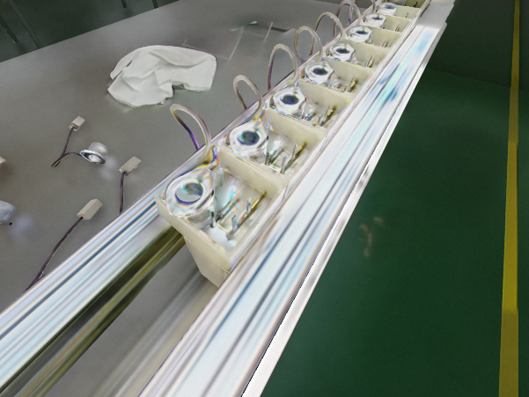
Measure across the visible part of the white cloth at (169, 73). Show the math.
Physical size ~ 20.9 cm
Endpoints: (110, 78), (214, 70)
Size in pixels = sqrt((214 - 110)**2 + (78 - 70)**2) = 104 px
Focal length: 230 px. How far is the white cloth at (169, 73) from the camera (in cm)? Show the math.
Depth = focal length * physical size / size in pixels = 230 * 20.9 / 104 = 46.2 cm
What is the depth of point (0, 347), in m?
0.094
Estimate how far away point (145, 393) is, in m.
0.084
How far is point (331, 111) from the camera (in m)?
0.184
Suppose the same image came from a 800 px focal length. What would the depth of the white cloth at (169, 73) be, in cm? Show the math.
Depth = focal length * physical size / size in pixels = 800 * 20.9 / 104 = 160.8 cm
